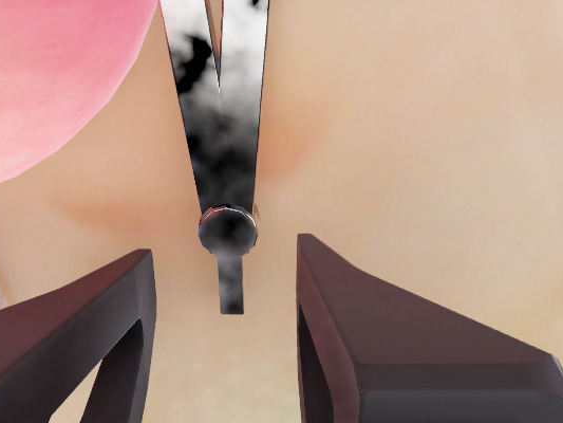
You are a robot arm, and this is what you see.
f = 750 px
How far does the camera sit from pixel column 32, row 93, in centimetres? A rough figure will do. From the lens, pixel column 32, row 93 is about 8 centimetres away.
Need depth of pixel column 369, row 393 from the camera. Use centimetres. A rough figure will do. The range from the camera to pixel column 369, row 393 is 6 centimetres.
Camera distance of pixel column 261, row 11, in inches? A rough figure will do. Pixel column 261, row 11 is at a depth of 5 inches.
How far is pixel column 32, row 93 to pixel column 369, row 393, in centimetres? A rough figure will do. The Euclidean distance from pixel column 32, row 93 to pixel column 369, row 393 measures 5 centimetres.
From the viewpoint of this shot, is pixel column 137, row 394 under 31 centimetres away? Yes
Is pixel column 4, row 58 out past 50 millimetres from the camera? Yes
